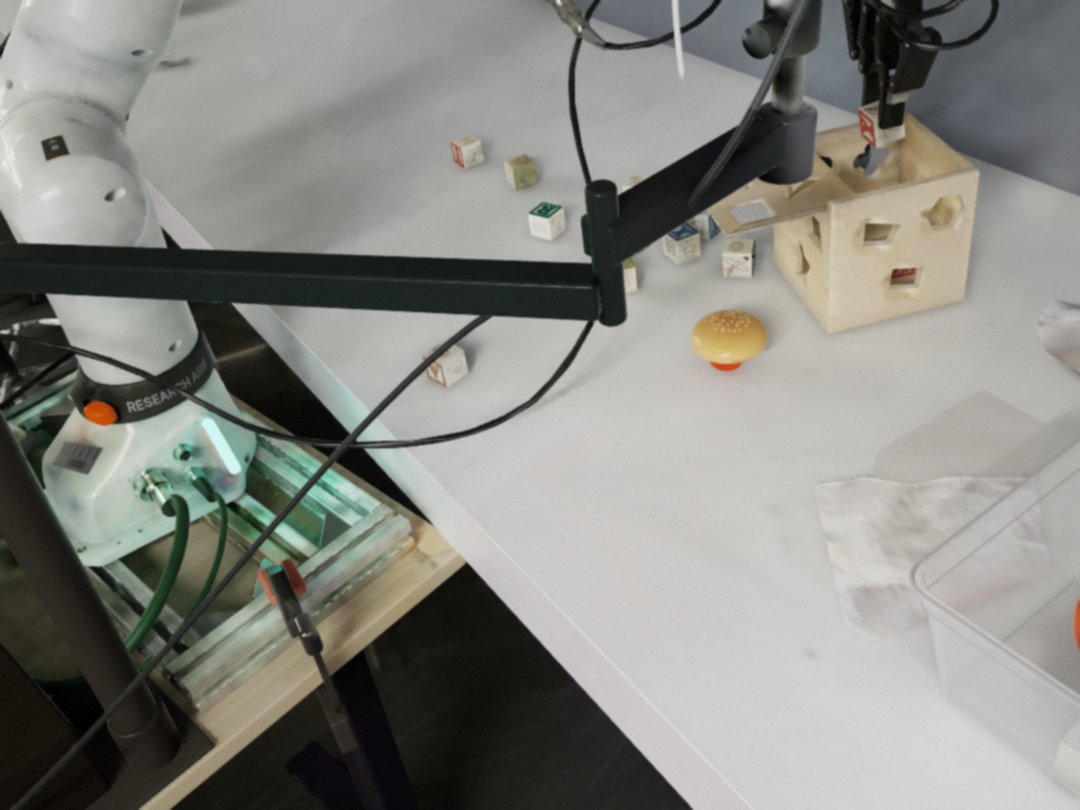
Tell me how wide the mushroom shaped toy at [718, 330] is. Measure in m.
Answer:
About 0.07 m, judging by the image.
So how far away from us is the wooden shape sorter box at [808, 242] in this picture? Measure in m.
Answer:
I'd say 1.05 m.
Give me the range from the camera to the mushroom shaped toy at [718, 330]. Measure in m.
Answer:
Depth: 1.00 m.
